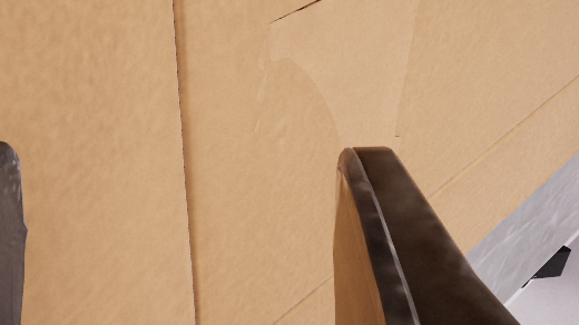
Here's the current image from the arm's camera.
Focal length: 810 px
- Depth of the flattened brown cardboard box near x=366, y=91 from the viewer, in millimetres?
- 213 millimetres
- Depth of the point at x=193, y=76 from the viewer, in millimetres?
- 159 millimetres
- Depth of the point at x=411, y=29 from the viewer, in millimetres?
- 214 millimetres
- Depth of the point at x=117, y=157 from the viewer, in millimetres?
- 145 millimetres
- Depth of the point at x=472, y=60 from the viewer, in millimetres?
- 254 millimetres
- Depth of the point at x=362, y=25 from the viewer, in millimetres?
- 195 millimetres
